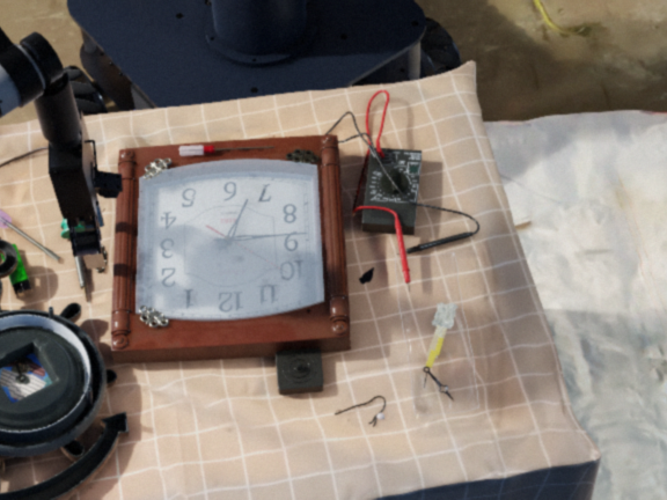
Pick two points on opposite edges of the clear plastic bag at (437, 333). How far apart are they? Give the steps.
Actual size ≈ 7.8 cm
Edge pixels: (405, 338), (467, 329)
Size in pixels = √((467 − 405)² + (338 − 329)²) = 63 px
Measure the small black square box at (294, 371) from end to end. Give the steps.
Actual size ≈ 5.7 cm
Edge pixels: (276, 373), (322, 369)
Size in pixels = √((322 − 276)² + (373 − 369)²) = 46 px
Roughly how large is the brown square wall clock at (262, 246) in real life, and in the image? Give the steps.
Actual size ≈ 29.8 cm
Edge pixels: (113, 256), (345, 242)
Size in pixels = √((345 − 113)² + (256 − 242)²) = 232 px
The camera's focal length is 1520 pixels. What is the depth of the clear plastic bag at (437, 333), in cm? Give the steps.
Depth = focal length × actual size ÷ size in pixels = 1520 × 7.8 ÷ 63 = 188.2 cm
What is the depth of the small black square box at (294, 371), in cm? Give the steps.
Depth = focal length × actual size ÷ size in pixels = 1520 × 5.7 ÷ 46 = 188.3 cm
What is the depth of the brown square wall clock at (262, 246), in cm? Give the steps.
Depth = focal length × actual size ÷ size in pixels = 1520 × 29.8 ÷ 232 = 195.2 cm
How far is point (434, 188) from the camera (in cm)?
203.6
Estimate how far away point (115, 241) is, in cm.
197.0
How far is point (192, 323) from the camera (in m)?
1.892
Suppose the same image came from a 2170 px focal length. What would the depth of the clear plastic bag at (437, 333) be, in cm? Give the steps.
Depth = focal length × actual size ÷ size in pixels = 2170 × 7.8 ÷ 63 = 268.7 cm
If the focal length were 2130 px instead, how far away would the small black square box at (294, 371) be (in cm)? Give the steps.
Depth = focal length × actual size ÷ size in pixels = 2130 × 5.7 ÷ 46 = 263.9 cm
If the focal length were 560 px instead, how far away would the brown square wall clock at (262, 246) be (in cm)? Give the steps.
Depth = focal length × actual size ÷ size in pixels = 560 × 29.8 ÷ 232 = 71.9 cm
